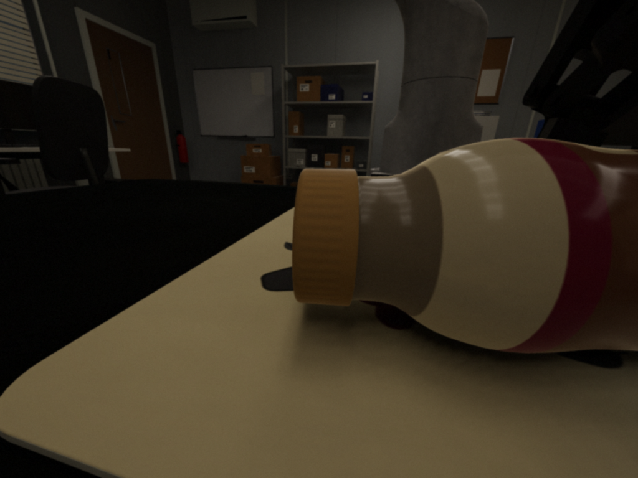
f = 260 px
### How far away does point (x=391, y=340) sit from the point where this was shot?
7.7cm.

### closer to camera: point (x=631, y=23) or point (x=161, y=452)?
Point (x=161, y=452).

### How long would a straight line from point (x=279, y=391) to point (x=391, y=340) be?
3.6cm.

### Quick one: depth of point (x=497, y=268)?
5.0cm.

